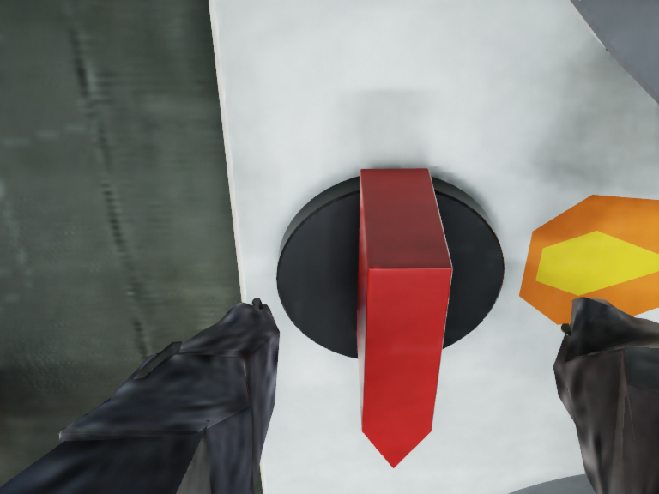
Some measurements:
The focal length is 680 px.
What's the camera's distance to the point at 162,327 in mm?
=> I'd estimate 139 millimetres.
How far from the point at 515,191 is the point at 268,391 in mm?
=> It's about 42 millimetres.
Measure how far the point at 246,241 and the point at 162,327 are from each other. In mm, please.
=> Close to 52 millimetres.
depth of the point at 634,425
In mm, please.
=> 64 millimetres from the camera.
